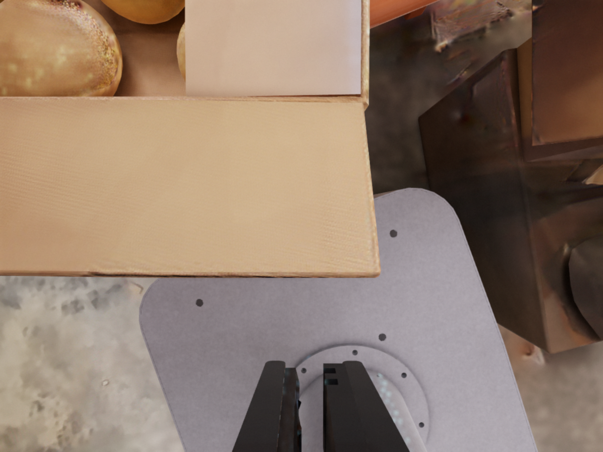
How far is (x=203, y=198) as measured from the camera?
0.09m

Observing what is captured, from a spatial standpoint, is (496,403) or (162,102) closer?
(162,102)

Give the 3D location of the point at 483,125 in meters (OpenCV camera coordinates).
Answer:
(0.304, -0.169, 0.590)

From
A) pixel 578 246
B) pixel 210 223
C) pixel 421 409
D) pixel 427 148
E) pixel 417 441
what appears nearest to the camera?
pixel 210 223

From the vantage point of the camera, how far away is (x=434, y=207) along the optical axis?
56.1cm

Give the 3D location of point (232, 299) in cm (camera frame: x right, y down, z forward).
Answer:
(-11.1, 11.8, 56.9)

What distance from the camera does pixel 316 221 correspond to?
0.09 meters

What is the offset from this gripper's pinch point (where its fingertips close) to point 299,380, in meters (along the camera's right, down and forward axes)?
(-0.005, 0.214, 0.499)

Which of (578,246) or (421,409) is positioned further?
(421,409)

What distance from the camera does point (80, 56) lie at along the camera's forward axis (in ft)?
0.45

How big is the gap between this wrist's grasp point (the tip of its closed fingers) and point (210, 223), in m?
0.05

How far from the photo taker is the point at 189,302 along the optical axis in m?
0.57

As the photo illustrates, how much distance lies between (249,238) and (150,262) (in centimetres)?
2.4

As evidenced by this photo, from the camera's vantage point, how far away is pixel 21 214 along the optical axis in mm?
89

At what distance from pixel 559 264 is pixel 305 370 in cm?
41.7

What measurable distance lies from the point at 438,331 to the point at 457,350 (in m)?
0.04

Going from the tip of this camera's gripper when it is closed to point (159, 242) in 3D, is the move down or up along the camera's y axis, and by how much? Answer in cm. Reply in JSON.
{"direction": "up", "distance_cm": 2.9}

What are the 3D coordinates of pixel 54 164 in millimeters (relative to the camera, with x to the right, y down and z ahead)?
(-67, -17, 96)

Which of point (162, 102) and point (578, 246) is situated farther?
point (578, 246)

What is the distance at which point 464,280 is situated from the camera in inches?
22.33

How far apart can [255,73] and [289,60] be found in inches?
0.44

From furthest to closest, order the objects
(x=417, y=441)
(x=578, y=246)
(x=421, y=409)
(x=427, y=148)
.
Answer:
(x=427, y=148)
(x=421, y=409)
(x=578, y=246)
(x=417, y=441)

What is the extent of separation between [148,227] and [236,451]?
0.201 ft

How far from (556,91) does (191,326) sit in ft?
1.87

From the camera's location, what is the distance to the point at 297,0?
10.8 cm

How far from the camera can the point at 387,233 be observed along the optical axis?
0.56m

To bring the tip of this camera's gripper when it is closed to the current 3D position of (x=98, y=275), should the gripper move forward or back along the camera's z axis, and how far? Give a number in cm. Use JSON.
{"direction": "forward", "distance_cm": 1.7}
